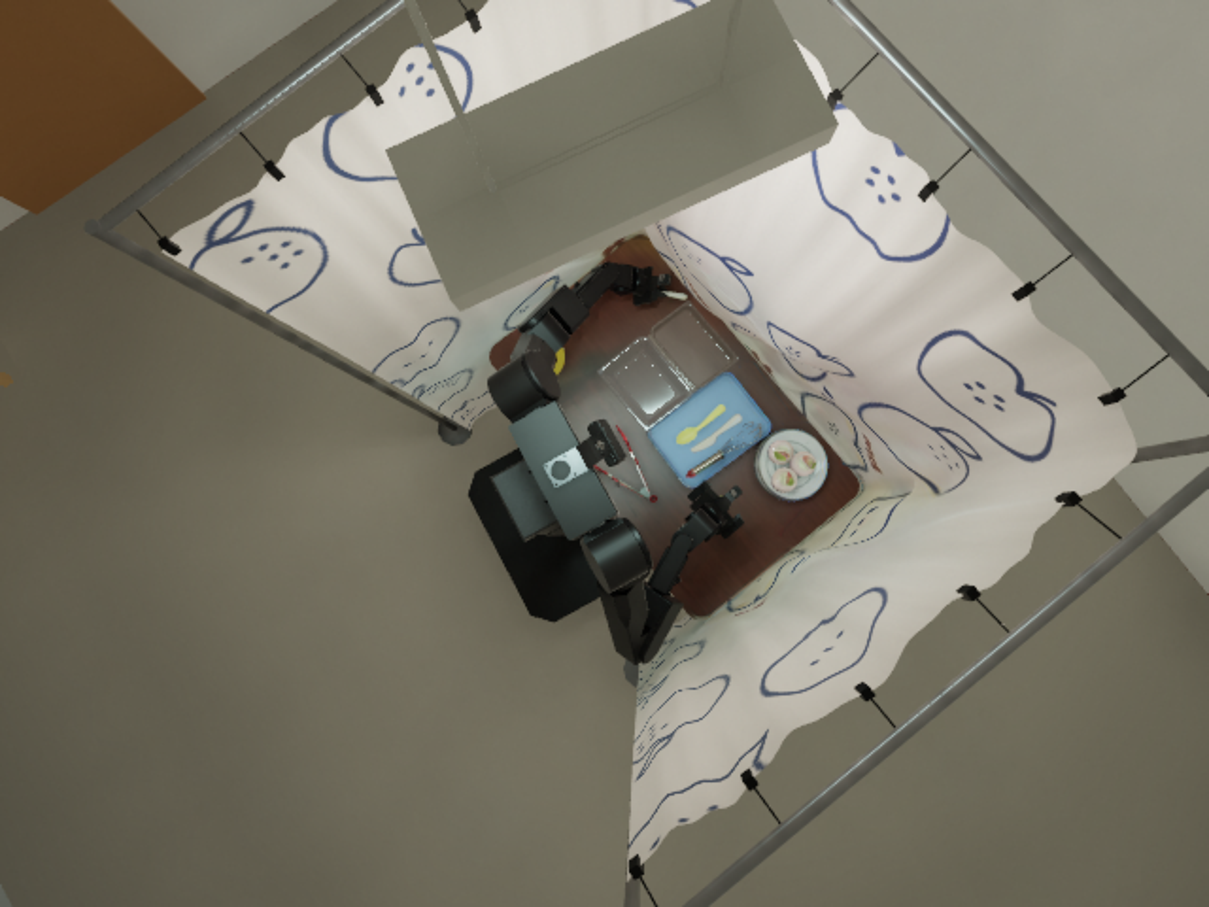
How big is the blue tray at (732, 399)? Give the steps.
Actual size: about 30.1 cm
Edges: (667, 461), (751, 398)
Apparent size = sqrt((751 - 667)^2 + (461 - 398)^2) = 105 px
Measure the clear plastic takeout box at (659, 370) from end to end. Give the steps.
Actual size: about 34.3 cm
Edges: (620, 402), (713, 329)
Apparent size = sqrt((713 - 620)^2 + (402 - 329)^2) = 118 px
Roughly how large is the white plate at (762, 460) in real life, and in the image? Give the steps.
Actual size: about 20.1 cm
Edges: (754, 464), (826, 464)
Apparent size = 826 - 754 = 72 px
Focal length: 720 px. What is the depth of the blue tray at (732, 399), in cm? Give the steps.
Distance = focal length * actual size / apparent size = 720 * 30.1 / 105 = 206.4 cm
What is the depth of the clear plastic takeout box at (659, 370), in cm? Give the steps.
Distance = focal length * actual size / apparent size = 720 * 34.3 / 118 = 209.3 cm
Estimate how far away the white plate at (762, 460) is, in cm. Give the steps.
Distance = focal length * actual size / apparent size = 720 * 20.1 / 72 = 201.0 cm
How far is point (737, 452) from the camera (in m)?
2.030
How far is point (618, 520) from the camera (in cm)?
144.1
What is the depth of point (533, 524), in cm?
153.1
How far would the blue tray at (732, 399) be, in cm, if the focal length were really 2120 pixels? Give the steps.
Distance = focal length * actual size / apparent size = 2120 * 30.1 / 105 = 607.7 cm
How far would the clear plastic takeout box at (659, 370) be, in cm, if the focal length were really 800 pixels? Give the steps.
Distance = focal length * actual size / apparent size = 800 * 34.3 / 118 = 232.5 cm
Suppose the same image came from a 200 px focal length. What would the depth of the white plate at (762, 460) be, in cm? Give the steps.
Distance = focal length * actual size / apparent size = 200 * 20.1 / 72 = 55.8 cm
